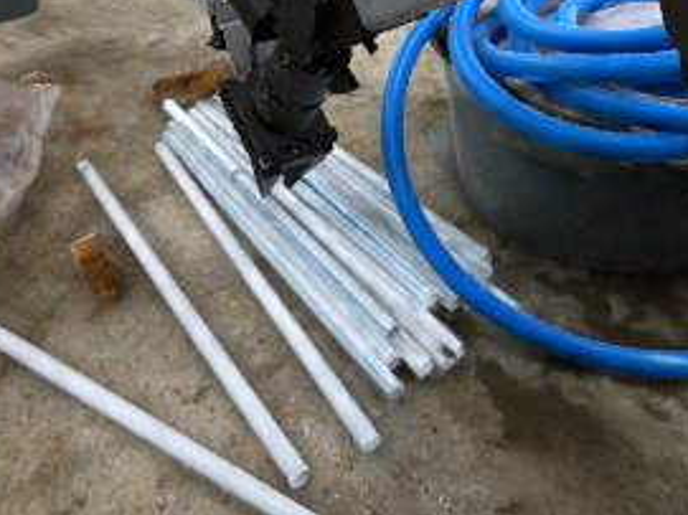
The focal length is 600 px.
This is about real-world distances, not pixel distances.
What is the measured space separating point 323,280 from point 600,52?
1.001ft

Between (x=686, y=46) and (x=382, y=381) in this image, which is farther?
(x=382, y=381)

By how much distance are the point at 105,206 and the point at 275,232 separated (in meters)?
0.192

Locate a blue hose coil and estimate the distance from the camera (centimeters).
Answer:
(633, 72), 43.0 centimeters

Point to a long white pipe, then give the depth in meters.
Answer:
[199, 135], 0.721 meters

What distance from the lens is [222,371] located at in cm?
49.1

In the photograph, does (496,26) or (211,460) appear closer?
(211,460)

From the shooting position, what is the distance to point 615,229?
1.820ft

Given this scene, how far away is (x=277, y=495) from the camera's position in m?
0.420

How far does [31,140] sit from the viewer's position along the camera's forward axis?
632 mm

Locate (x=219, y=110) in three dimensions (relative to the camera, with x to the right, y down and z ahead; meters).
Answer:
(-0.170, -0.201, 0.797)

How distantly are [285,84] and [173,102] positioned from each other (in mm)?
379

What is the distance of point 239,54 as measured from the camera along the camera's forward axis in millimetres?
527

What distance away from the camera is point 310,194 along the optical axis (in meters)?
0.649

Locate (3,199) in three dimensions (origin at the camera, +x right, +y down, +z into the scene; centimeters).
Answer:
(-35.5, -6.2, 61.5)

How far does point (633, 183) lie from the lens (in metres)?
0.504

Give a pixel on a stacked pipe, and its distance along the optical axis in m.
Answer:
[384, 237], 0.593 m

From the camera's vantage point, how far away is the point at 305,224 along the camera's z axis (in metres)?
0.616

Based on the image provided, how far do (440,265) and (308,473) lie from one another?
200 mm

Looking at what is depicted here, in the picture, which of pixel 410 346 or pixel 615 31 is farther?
pixel 410 346
